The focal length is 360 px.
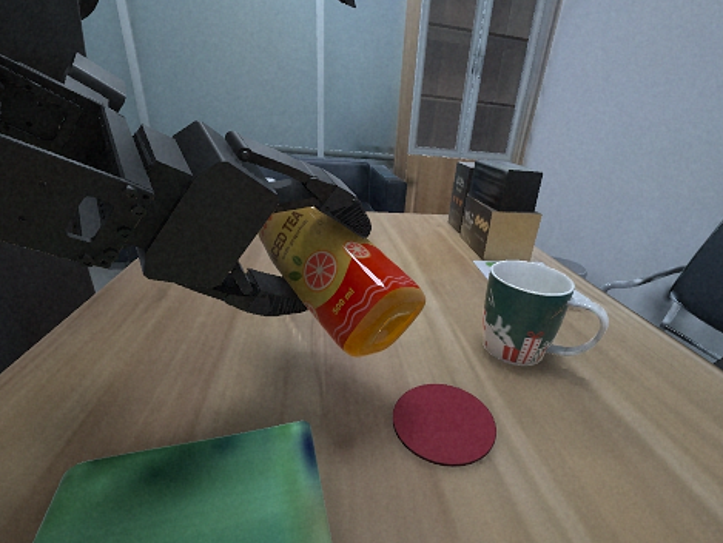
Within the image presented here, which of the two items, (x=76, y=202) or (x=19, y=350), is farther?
(x=19, y=350)

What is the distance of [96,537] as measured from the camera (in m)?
0.207

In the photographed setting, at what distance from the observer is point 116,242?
6.79 inches

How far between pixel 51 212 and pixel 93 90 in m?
0.127

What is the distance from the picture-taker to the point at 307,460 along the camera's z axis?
0.247m

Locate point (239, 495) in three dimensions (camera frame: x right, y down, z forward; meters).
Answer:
(-0.071, 0.137, 0.226)

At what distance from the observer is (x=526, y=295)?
341mm

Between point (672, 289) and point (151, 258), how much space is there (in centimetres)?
161.2

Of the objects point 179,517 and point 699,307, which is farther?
point 699,307

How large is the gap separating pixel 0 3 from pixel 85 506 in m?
0.517

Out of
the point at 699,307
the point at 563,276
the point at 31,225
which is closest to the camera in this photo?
the point at 31,225

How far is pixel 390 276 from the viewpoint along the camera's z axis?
0.850 feet

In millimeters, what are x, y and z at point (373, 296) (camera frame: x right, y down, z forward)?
(11, 18, 246)

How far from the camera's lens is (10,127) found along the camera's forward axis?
208 mm

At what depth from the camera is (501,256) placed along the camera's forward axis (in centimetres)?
67.6

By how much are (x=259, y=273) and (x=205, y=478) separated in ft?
0.471

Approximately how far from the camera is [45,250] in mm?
162
